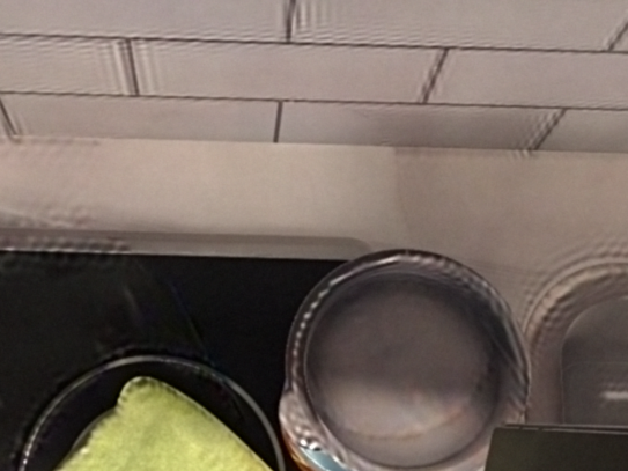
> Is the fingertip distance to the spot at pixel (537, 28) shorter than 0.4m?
yes
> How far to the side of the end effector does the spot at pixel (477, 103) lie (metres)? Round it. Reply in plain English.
The lateral shift required before the jaws line up with the spot at pixel (477, 103) is 0.09m to the right.
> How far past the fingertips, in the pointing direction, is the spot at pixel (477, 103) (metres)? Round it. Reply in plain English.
Measured along the approach axis, the fingertips are short of the spot at pixel (477, 103) by 0.23m.
